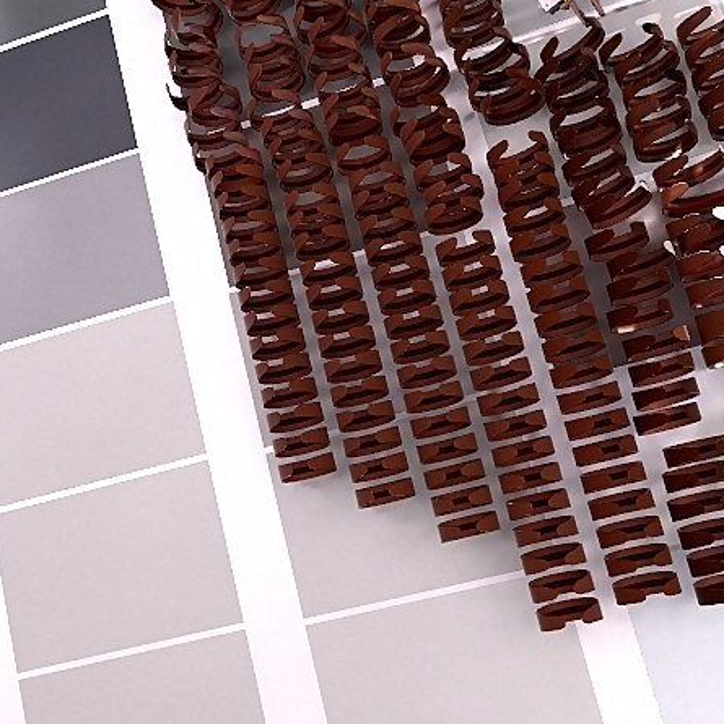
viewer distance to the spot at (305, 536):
196 centimetres
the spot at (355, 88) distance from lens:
208 centimetres
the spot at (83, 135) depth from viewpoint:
217 centimetres
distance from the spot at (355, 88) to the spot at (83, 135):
68 centimetres
